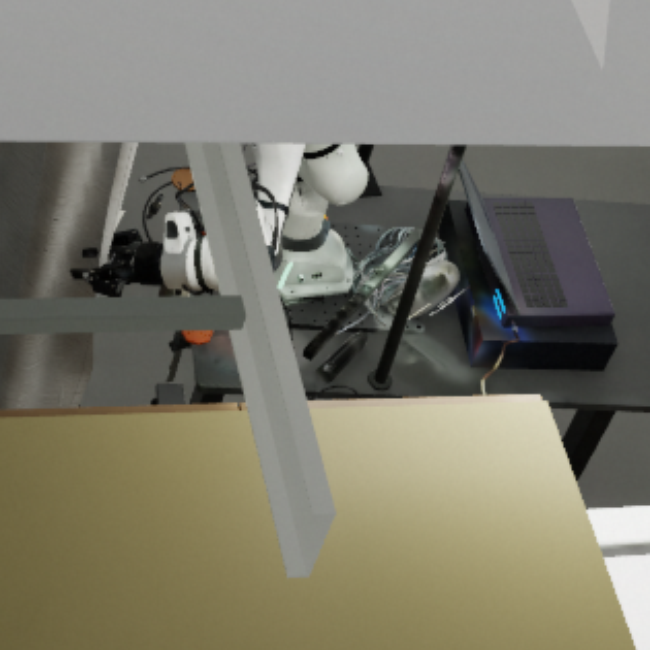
the depth at the spot at (128, 644), in meters? 1.89 m
Please report the distance between the lens and the spot at (353, 469). In meters, please. 2.10 m
Taking depth into account, what's the distance between the spot at (128, 644) and the spot at (320, 376), in meters? 2.04 m
What is the distance between the camera and the spot at (87, 576), in meters? 1.93 m
